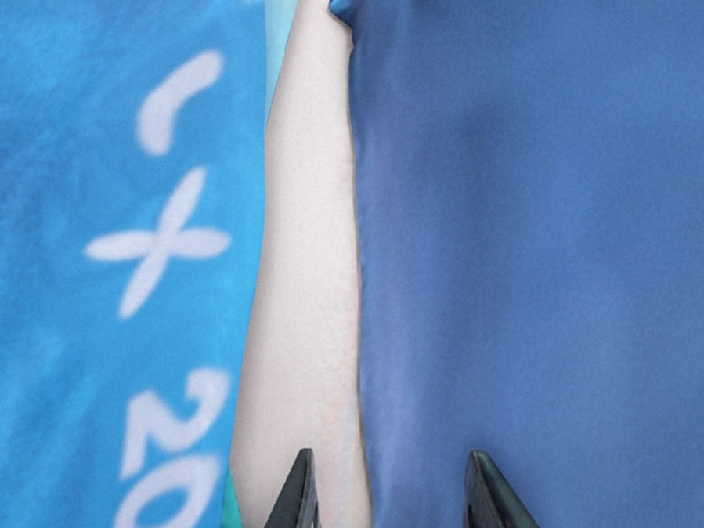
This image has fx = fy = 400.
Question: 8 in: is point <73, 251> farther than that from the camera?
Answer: No.

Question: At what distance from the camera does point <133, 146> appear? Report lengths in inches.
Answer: ~4.7 in.

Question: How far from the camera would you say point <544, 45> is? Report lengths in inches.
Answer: ~5.9 in.

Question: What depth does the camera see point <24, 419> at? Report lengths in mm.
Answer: ~111 mm.

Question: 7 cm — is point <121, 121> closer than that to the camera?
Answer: No.

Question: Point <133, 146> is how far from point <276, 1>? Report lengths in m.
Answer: ~0.085 m.

